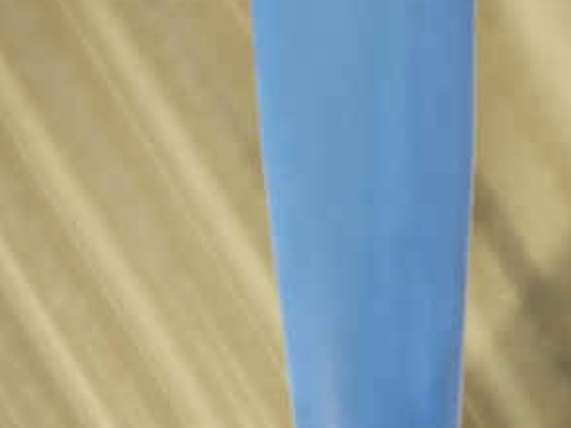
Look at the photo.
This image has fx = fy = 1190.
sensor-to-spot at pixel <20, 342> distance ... 167 millimeters
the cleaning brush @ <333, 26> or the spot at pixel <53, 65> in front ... the cleaning brush @ <333, 26>
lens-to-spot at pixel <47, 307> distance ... 155 millimeters
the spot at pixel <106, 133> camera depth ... 132 millimeters
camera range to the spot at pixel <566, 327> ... 96 millimeters
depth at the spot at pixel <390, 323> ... 68 millimeters
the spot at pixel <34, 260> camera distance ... 152 millimeters
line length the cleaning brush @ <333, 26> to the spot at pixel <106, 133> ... 74 millimeters
